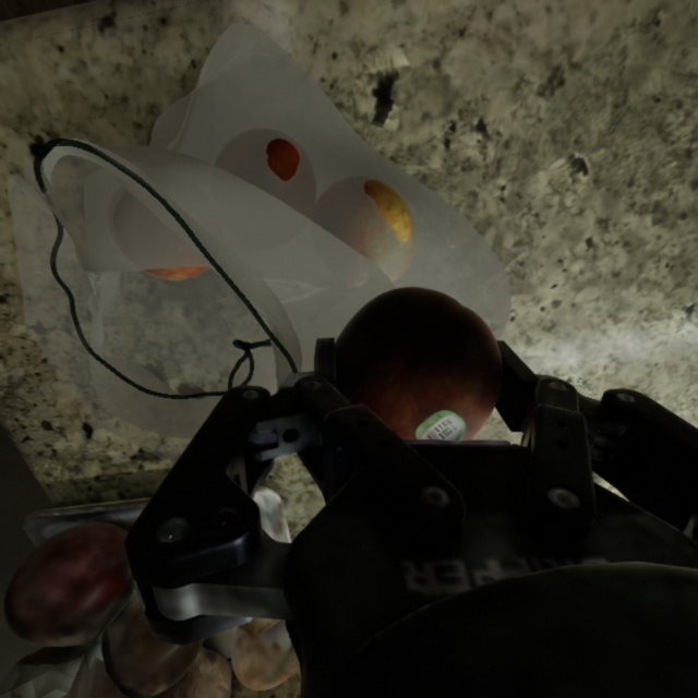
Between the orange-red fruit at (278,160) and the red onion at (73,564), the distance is 0.363 meters.
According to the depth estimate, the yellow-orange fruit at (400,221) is 0.231 meters from the camera.
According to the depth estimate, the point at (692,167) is 0.275 meters from the camera.
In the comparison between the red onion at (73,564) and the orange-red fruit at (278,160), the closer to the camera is the orange-red fruit.
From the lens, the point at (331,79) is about 0.247 meters away.
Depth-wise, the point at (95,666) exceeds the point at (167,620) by 0.260 meters.
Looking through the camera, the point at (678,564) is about 0.070 meters away.
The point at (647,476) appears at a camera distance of 0.115 meters.
